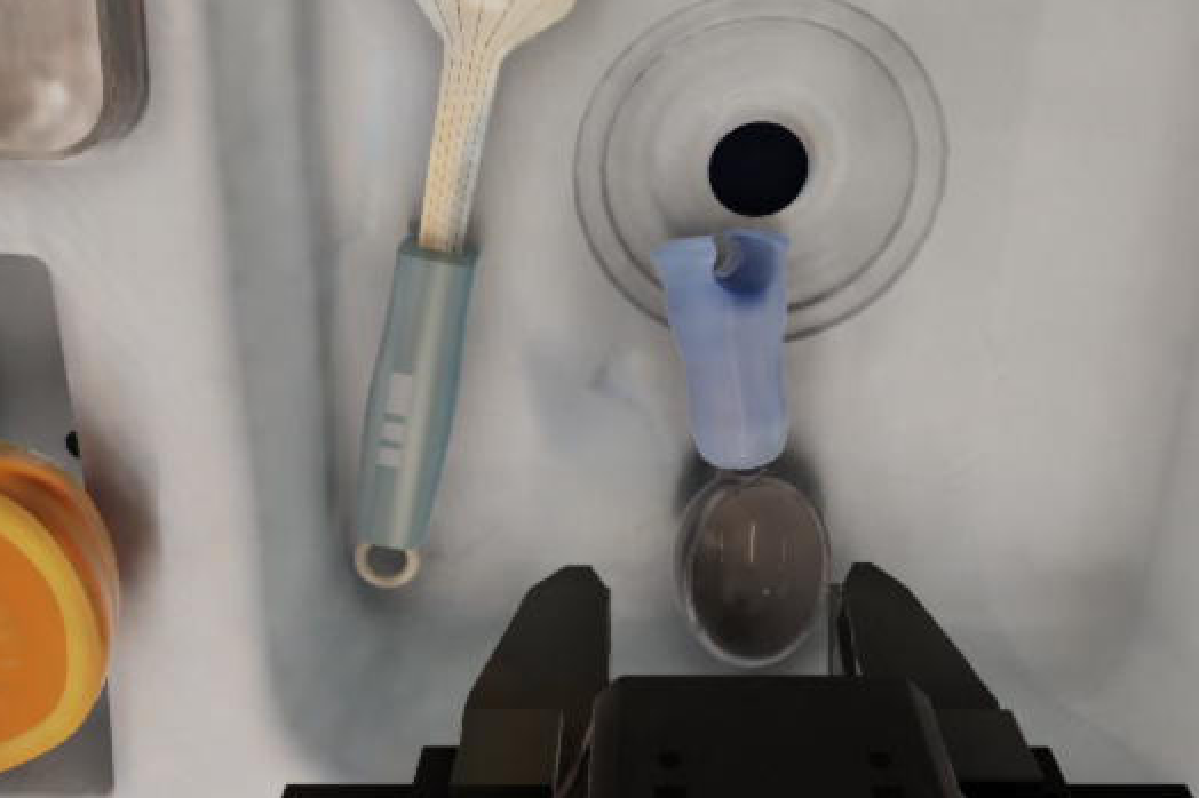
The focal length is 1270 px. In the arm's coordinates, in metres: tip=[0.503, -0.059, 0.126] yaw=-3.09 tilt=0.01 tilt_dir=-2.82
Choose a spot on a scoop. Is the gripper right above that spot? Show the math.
Scoop: at (737, 552)
Where the gripper would land: (693, 420)
Error right in the image ≈ 0.010 m
Error up in the image ≈ -0.028 m
Image right, in the arm's axes = (cos(yaw), sin(yaw)) = (cos(-3.09), sin(-3.09)) = (-0.999, -0.052)
Image up, in the arm's axes = (-sin(yaw), cos(yaw)) = (0.052, -0.999)
Move = error right × image right + error up × image up = 0.010 × (-0.999, -0.052) + (-0.028) × (0.052, -0.999) = (-0.011, 0.027) m
New position = tip + move = (0.503, -0.059) + (-0.011, 0.027) = (0.492, -0.032) m
Distance to move = √((-0.011)² + 0.027²) = 0.029 m
Lined up (within 0.02 m)? 0.029 ≥ 0.02, so no
